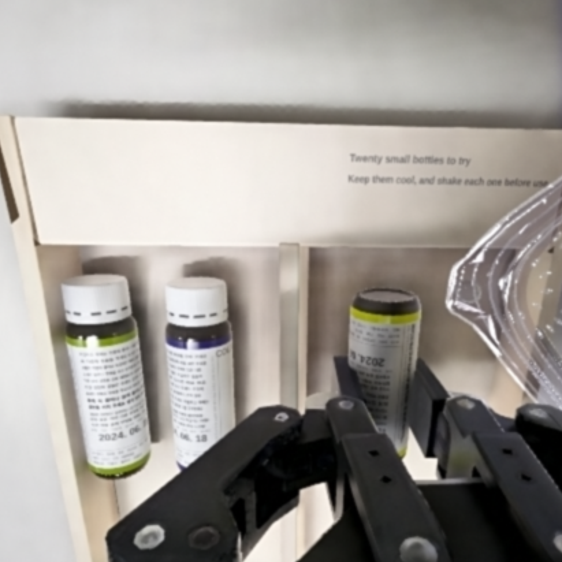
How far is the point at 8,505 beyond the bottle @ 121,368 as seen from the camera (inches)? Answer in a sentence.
I'd say 1.6 inches.
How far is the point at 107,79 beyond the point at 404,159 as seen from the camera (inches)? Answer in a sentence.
I'd say 1.0 inches.
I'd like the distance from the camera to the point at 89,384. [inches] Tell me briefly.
Roughly 6.2 inches from the viewpoint.
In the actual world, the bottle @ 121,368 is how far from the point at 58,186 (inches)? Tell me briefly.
Approximately 2.5 inches.
